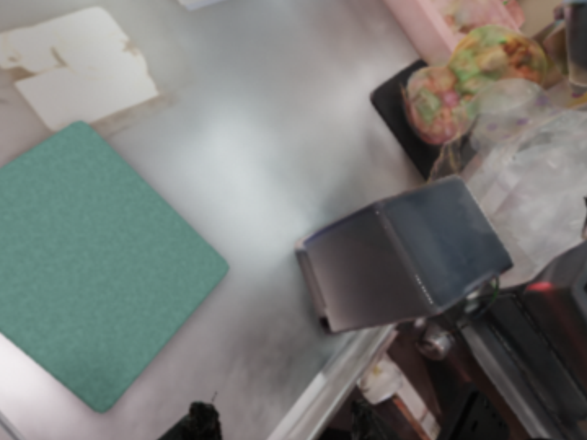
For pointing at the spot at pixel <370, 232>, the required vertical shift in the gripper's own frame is down.
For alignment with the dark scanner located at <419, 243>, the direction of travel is right.
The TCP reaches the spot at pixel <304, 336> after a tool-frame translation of 1 centimeter right, 15 centimeters down and 28 centimeters forward.
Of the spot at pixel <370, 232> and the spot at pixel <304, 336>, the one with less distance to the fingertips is the spot at pixel <370, 232>.
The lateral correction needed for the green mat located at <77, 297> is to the left.
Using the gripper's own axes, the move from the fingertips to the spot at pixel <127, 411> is 12 centimeters left, 16 centimeters down and 18 centimeters forward.
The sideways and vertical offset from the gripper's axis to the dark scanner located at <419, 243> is 10 centimeters right and 4 centimeters down.
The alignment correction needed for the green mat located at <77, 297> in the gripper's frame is 16 centimeters left and 7 centimeters down.
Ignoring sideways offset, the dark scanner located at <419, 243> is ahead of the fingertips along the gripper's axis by 25 centimeters.
